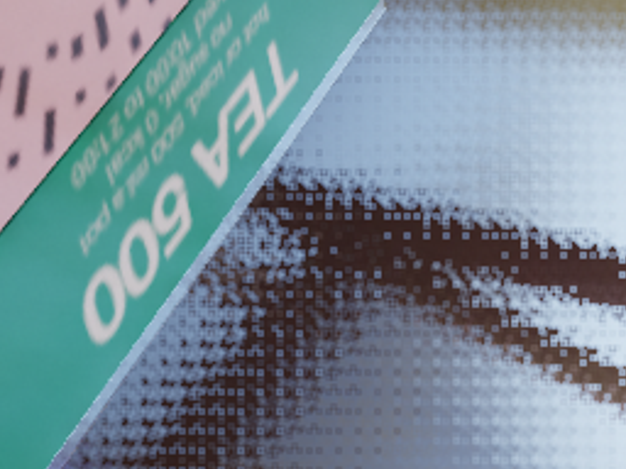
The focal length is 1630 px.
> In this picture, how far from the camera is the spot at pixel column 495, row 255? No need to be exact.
Roughly 11 in.
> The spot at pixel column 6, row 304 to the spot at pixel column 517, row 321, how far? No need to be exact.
Roughly 6 in.
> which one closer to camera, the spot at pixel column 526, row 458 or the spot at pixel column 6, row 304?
The spot at pixel column 6, row 304.
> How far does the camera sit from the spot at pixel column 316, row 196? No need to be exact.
Roughly 8 in.
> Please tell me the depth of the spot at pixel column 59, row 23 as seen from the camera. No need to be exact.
Roughly 6 in.
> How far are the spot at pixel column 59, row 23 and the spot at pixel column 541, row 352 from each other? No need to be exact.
Roughly 7 in.
